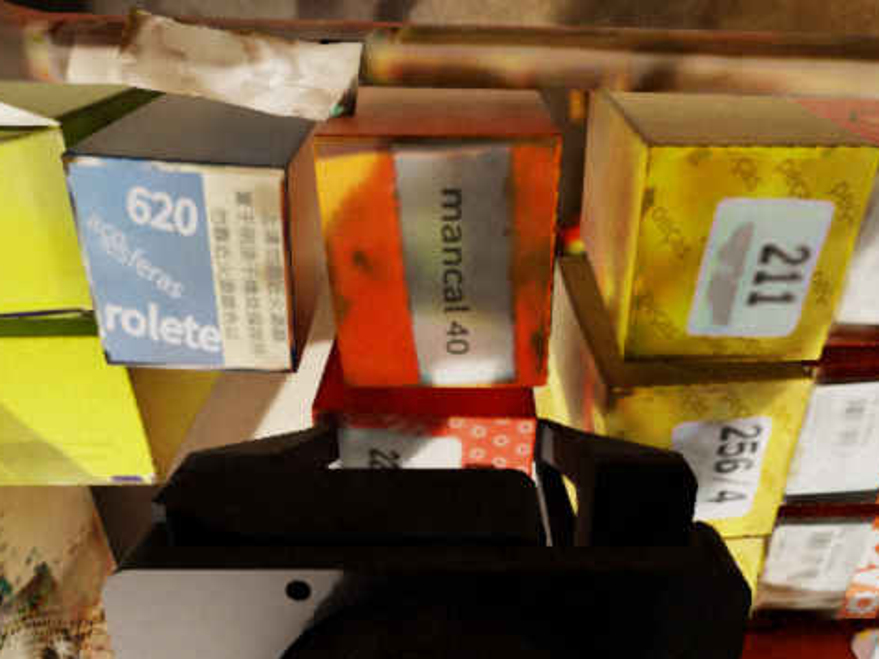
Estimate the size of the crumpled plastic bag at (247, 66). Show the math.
Physical span ≈ 5.5 cm
Opposite edges: (120, 48), (358, 83)
Span in pixels = √((358 - 120)² + (83 - 48)²) = 241 px
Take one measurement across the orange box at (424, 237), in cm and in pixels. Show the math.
Physical span ≈ 5.2 cm
Opposite edges: (323, 237), (555, 237)
Span in pixels = 555 - 323 = 232 px
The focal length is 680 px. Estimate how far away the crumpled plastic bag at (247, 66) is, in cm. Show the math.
Depth = focal length × physical span / span in pixels = 680 × 5.5 / 241 = 15.5 cm
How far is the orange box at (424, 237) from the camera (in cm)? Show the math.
Depth = focal length × physical span / span in pixels = 680 × 5.2 / 232 = 15.2 cm
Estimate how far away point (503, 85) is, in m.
0.167
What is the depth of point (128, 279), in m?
0.172
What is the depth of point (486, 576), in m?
0.105
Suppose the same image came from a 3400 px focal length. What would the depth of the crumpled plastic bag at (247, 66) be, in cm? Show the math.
Depth = focal length × physical span / span in pixels = 3400 × 5.5 / 241 = 77.6 cm
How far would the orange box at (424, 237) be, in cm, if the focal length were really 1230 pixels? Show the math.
Depth = focal length × physical span / span in pixels = 1230 × 5.2 / 232 = 27.6 cm
